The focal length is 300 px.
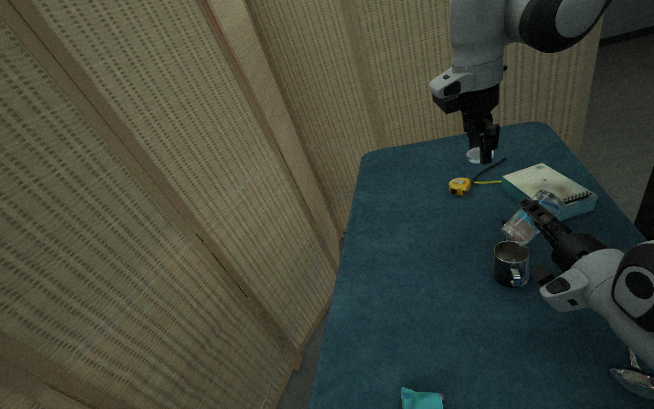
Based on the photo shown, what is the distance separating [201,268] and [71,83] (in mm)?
622

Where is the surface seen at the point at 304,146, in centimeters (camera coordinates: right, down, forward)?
(-13.9, -36.0, 186.6)

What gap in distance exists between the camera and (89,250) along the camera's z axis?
2.480 ft

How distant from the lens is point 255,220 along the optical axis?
3.999ft

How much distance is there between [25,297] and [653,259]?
3.537 ft

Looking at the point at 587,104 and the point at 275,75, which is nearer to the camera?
the point at 587,104

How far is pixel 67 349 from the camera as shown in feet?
2.335

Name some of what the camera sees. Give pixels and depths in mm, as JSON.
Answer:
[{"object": "metal container", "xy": [500, 273], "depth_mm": 653}, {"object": "metal ladle", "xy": [640, 381], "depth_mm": 472}]

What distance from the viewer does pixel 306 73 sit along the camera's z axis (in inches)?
63.36

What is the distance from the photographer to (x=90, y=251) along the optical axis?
0.758 meters

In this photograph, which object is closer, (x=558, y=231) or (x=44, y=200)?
(x=558, y=231)

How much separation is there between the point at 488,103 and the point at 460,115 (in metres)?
1.014

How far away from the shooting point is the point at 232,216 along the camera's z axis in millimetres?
1130

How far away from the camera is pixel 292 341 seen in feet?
4.796

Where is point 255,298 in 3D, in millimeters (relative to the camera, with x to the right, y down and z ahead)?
(-294, 389, 1251)

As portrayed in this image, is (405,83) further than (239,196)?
Yes

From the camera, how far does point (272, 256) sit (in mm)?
1312

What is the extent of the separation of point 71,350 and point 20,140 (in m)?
0.493
